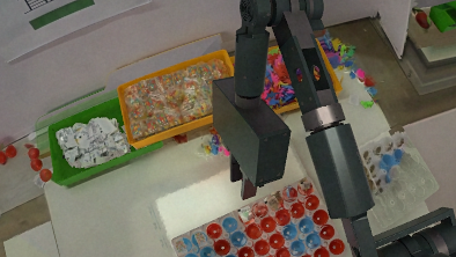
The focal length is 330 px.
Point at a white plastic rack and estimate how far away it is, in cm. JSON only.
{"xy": [384, 169], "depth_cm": 66.8}
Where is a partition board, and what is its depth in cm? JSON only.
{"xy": [392, 6], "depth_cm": 73.2}
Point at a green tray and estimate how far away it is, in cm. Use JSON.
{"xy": [65, 173], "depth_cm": 63.4}
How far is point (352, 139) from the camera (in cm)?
34.7
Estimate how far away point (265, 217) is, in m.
0.63
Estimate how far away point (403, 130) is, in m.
0.71
